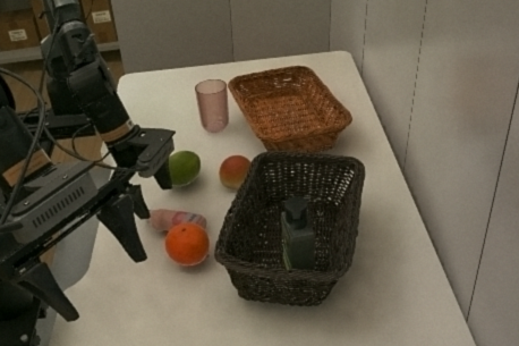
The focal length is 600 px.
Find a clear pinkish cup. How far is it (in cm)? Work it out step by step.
Location: (217, 90)
Edges: (209, 79), (218, 132)
Apparent size = sqrt((218 - 209)^2 + (132 - 79)^2) = 54 px
True size ≈ 11.6 cm
Distance = focal length * true size / apparent size = 600 * 11.6 / 54 = 128.9 cm
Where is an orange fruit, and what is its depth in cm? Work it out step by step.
Location: (185, 241)
Edges: (164, 243), (209, 243)
Apparent size = 209 - 164 = 45 px
True size ≈ 7.4 cm
Distance = focal length * true size / apparent size = 600 * 7.4 / 45 = 98.7 cm
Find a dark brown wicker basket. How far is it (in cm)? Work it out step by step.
Location: (231, 239)
Edges: (224, 217), (356, 237)
Apparent size = sqrt((356 - 224)^2 + (237 - 217)^2) = 134 px
True size ≈ 19.7 cm
Distance = focal length * true size / apparent size = 600 * 19.7 / 134 = 88.2 cm
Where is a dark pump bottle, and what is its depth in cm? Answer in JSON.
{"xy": [291, 230], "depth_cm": 85.2}
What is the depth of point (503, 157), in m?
0.67
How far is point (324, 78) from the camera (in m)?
1.46
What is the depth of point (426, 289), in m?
0.90
